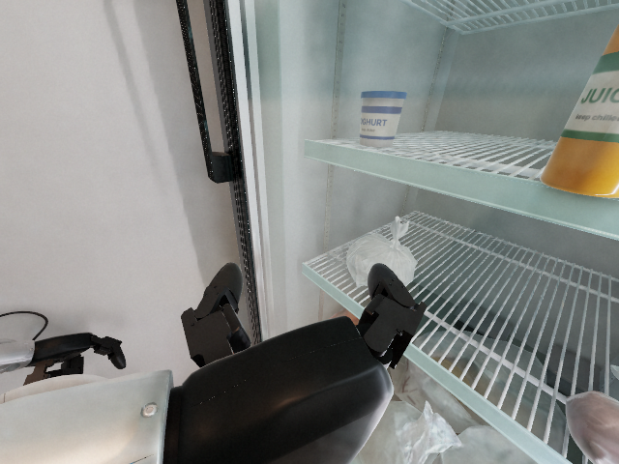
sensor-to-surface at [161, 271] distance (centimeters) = 61.6
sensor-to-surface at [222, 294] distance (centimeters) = 15.1
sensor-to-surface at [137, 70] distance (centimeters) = 44.1
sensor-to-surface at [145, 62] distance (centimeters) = 44.4
